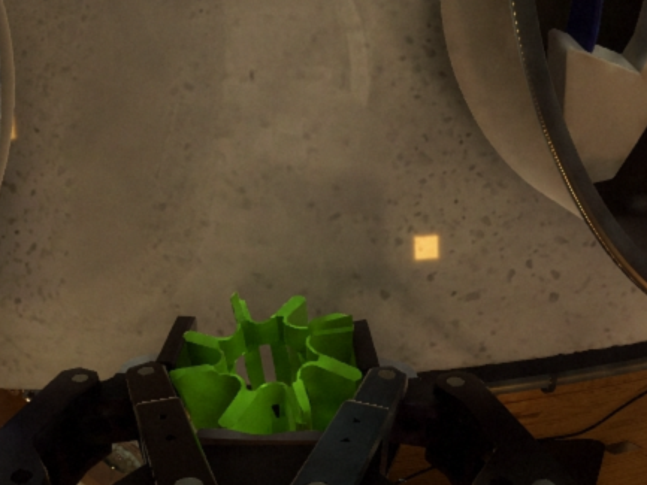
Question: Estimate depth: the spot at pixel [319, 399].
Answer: 17.5 centimetres

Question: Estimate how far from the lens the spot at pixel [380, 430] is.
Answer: 12.7 centimetres

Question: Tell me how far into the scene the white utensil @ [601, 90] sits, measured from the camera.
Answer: 16.7 centimetres

